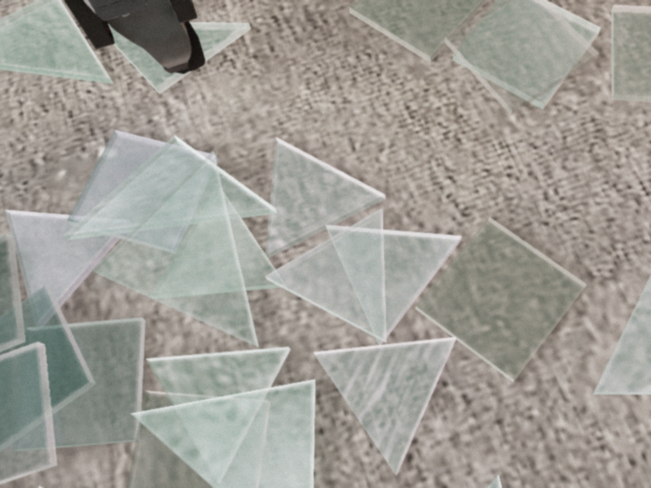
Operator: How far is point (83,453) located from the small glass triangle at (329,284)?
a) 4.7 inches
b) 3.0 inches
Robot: a
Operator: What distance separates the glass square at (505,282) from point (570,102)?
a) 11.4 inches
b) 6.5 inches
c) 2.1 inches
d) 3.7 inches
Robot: d
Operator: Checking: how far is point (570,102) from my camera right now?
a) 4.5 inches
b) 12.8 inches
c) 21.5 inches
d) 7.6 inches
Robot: b
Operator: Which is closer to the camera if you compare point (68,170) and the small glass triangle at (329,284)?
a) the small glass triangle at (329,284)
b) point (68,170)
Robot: a
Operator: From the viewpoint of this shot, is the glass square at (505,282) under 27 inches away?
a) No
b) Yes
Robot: b
